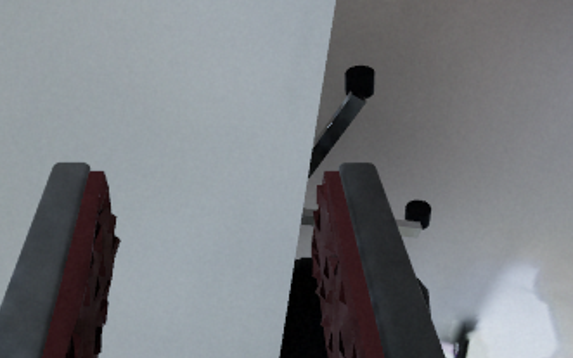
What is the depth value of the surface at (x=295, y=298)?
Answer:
70cm
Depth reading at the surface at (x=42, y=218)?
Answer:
7cm
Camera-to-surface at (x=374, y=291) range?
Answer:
7cm
